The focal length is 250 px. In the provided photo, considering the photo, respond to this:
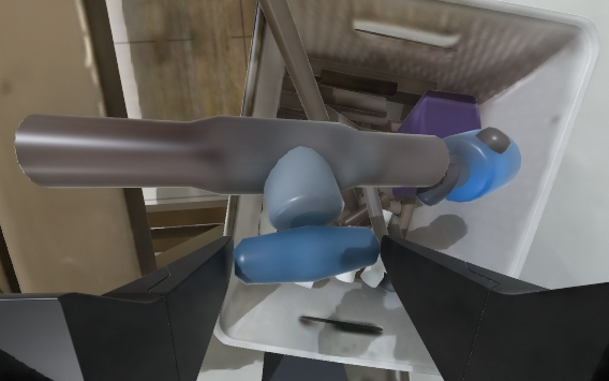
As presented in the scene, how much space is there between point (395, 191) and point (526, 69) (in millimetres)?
188

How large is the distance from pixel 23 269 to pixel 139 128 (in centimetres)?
19.3

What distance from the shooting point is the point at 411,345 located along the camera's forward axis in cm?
29.4

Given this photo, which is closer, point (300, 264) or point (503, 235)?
point (300, 264)

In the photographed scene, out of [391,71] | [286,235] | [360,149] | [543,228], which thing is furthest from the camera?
[543,228]

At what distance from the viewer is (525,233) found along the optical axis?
245 mm

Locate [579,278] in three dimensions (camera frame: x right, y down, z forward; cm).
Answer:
(39.4, 12.7, 36.5)

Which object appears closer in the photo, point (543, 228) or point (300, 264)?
point (300, 264)

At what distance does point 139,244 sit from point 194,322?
157mm

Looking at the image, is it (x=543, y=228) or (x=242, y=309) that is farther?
(x=543, y=228)

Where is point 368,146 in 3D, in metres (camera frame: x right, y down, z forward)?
(0.030, -0.021, 0.117)

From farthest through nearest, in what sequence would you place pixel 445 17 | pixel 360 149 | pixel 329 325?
pixel 329 325 → pixel 445 17 → pixel 360 149

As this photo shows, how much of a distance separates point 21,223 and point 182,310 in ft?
0.69

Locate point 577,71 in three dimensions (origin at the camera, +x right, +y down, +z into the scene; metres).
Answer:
(0.238, -0.104, 0.226)

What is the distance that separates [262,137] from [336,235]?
0.163ft

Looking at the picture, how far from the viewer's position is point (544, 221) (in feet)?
1.34

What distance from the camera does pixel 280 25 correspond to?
20.1 centimetres

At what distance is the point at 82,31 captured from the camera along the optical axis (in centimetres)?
15.4

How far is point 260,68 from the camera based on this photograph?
219 mm

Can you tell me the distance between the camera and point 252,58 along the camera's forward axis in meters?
0.21

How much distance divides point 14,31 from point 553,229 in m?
0.64

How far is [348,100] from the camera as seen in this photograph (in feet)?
1.09

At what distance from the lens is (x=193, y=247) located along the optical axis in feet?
1.21
